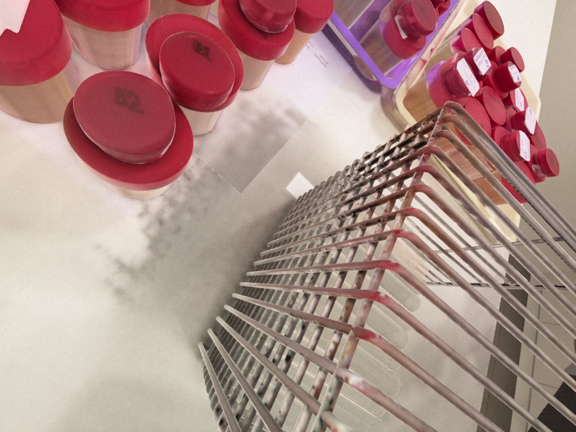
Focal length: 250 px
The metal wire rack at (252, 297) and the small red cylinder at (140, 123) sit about 0.107 m from each other.
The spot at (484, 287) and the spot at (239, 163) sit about 0.214 m from each other.
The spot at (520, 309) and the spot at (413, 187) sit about 0.053 m from each other.
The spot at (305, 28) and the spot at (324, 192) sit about 0.145 m from each other.
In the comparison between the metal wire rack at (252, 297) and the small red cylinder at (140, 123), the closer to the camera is the small red cylinder.
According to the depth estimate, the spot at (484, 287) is 0.189 m from the camera.
